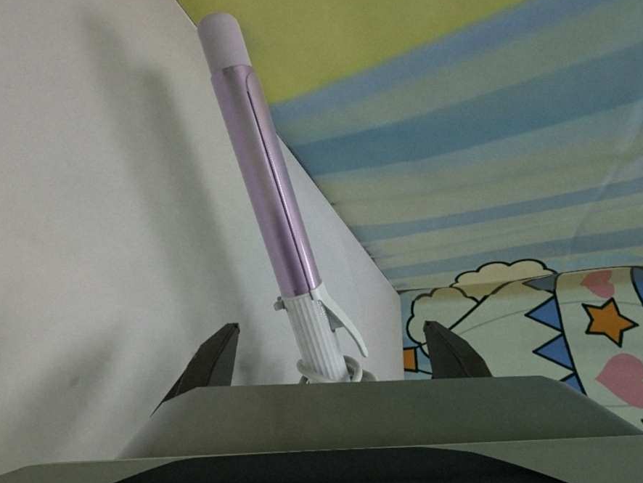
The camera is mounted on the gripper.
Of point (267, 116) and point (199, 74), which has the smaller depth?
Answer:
Point (267, 116).
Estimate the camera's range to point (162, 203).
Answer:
Approximately 0.212 m.
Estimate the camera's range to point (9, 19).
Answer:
Approximately 0.150 m.
